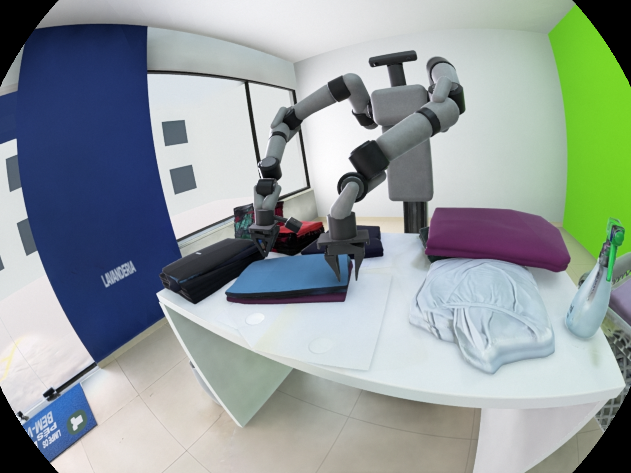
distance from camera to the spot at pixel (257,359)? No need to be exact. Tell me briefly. Roughly 1.01 m from the viewpoint.
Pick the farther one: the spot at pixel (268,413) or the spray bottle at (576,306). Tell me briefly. The spot at pixel (268,413) is further away.
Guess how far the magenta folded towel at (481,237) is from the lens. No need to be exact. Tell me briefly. Maybe 0.48 m.
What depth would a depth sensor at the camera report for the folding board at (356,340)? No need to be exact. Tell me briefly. 0.38 m, roughly.
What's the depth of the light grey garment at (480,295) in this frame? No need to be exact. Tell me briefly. Somewhere near 0.34 m.
